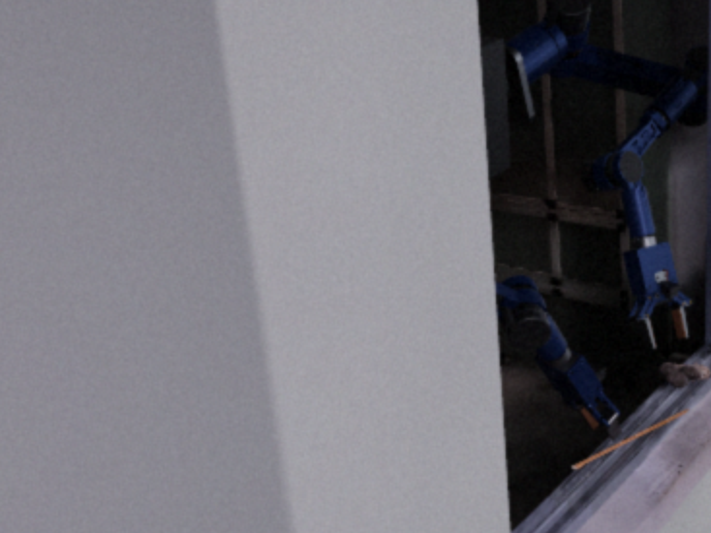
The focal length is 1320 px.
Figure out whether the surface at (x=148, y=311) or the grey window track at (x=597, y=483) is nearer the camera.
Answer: The surface at (x=148, y=311).
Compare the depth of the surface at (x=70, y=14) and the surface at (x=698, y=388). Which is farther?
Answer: The surface at (x=698, y=388).
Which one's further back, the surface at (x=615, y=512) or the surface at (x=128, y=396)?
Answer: The surface at (x=615, y=512).
